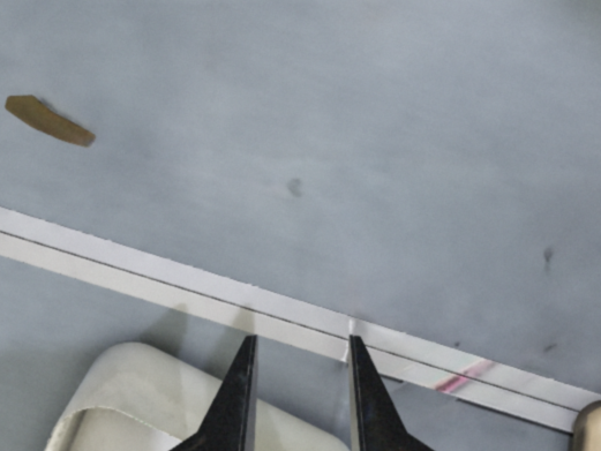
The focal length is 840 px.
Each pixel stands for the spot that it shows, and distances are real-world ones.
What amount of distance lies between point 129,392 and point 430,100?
107mm

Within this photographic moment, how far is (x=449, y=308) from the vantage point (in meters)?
0.232

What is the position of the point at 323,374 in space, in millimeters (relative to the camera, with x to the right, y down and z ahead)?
(7, 42, 236)

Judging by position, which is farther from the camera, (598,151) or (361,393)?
(598,151)

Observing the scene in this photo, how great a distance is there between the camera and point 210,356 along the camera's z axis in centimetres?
23.6

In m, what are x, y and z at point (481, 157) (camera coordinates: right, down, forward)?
(0.049, -0.018, 0.225)

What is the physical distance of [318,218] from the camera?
0.228 meters

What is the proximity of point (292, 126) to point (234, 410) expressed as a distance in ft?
0.371

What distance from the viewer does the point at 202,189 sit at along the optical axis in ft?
0.746

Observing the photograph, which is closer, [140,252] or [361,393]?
[361,393]

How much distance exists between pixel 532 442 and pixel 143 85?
14.8cm

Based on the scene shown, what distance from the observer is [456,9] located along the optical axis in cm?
21.8

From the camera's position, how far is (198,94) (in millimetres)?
223

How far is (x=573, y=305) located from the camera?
232 mm

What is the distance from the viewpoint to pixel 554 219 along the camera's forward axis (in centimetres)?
22.8

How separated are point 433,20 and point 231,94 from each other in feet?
0.185
